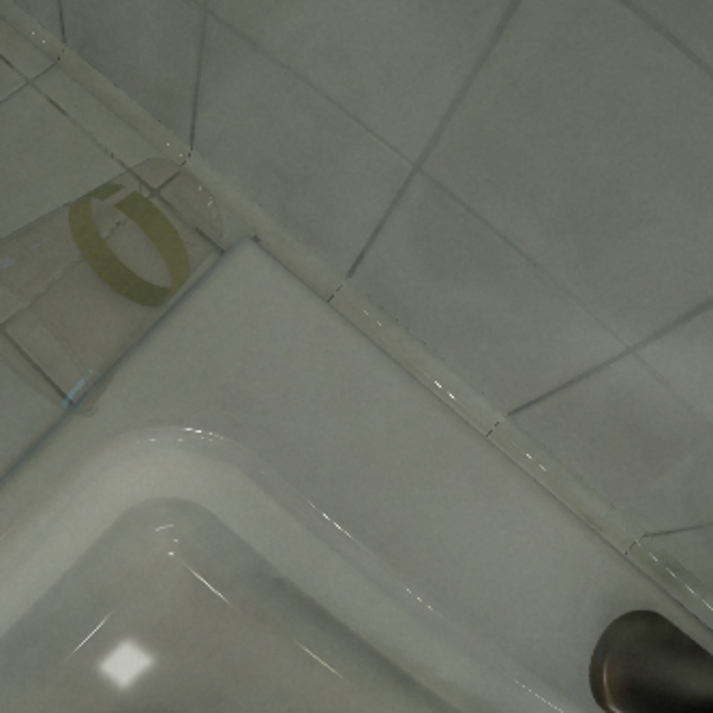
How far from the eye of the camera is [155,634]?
455mm

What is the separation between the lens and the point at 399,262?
1.007 feet

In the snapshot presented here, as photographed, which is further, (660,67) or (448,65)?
(448,65)

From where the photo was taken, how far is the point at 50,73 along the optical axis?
0.348 m

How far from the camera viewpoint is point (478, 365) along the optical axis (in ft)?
1.085

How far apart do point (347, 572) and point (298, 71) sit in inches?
9.51

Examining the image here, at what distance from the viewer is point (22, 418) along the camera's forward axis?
0.291m

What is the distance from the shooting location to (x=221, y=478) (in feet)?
1.163

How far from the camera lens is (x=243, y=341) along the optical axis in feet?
1.084

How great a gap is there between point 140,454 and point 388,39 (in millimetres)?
220

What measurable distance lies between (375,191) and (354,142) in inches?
0.98

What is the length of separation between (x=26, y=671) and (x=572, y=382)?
0.413m

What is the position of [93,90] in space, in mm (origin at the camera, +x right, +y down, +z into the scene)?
(-154, -154, 352)

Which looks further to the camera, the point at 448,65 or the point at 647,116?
the point at 448,65

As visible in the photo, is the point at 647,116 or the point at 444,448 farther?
the point at 444,448

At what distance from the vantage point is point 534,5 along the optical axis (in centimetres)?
16.7

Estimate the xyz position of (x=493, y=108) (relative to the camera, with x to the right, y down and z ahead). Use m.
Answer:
(0.046, -0.079, 0.206)
